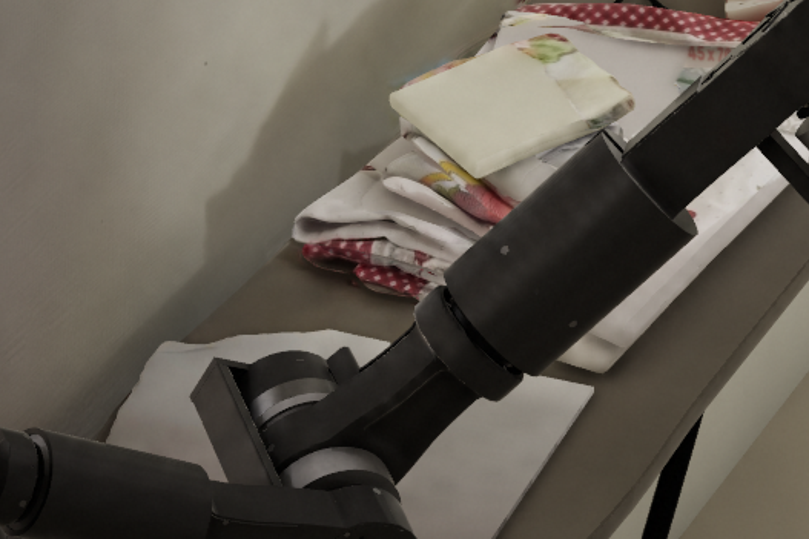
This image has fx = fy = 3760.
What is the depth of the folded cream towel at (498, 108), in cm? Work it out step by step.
Actual span: about 15.6 cm
Edges: (428, 137), (601, 67)
Span in the image = sqrt((601 - 428)^2 + (137 - 67)^2) = 187 px
Distance from the camera = focal length * actual span / span in the image = 3760 * 15.6 / 187 = 313.7 cm
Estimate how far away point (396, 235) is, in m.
2.97
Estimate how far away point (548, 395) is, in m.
2.84
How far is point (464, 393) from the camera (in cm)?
218.1
